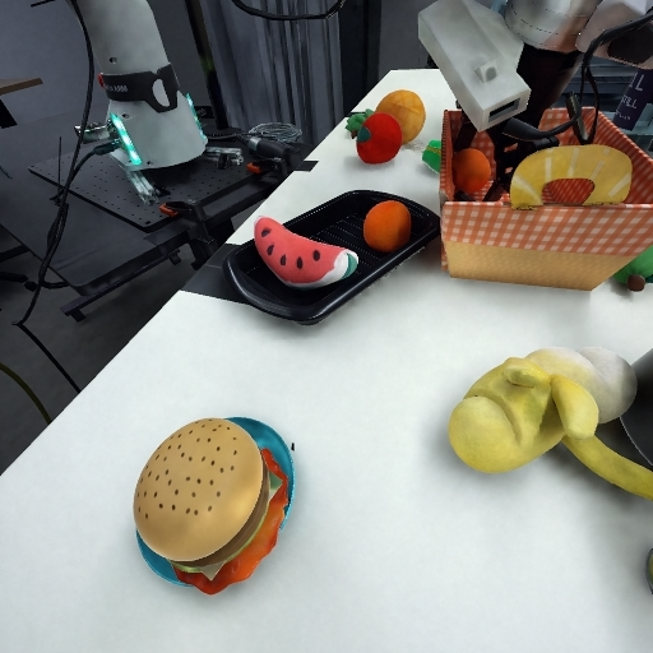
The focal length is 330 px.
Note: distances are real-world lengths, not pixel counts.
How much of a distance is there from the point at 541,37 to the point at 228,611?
0.449 m

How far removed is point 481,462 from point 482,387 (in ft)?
0.149

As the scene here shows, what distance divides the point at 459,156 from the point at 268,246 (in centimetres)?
29.1

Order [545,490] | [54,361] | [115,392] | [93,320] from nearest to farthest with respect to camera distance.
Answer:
[545,490] → [115,392] → [54,361] → [93,320]

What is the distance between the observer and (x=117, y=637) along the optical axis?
0.172m

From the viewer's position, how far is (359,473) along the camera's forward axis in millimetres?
220

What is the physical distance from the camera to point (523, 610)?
0.550 ft

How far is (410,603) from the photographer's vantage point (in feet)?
0.566

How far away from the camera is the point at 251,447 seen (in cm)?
17.7

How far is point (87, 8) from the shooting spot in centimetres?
46.9

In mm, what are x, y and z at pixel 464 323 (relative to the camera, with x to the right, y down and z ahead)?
(130, -3, 306)

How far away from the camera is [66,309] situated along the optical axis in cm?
144.2

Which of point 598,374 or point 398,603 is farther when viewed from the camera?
point 598,374

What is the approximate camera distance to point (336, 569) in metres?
0.185

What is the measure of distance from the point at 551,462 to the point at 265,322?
0.255m

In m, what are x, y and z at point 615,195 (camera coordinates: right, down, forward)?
(0.214, -0.097, 0.241)

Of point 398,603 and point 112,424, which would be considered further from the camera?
point 112,424

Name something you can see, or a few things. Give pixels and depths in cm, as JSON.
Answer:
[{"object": "red toy watermelon slice", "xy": [315, 260], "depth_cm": 30.0}, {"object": "toy hamburger", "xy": [205, 482], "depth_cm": 15.4}, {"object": "orange fruit", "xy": [475, 165], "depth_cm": 41.7}, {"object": "yellow toy banana", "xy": [583, 381], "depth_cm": 19.5}, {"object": "red toy fruit", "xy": [380, 130], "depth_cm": 53.6}]
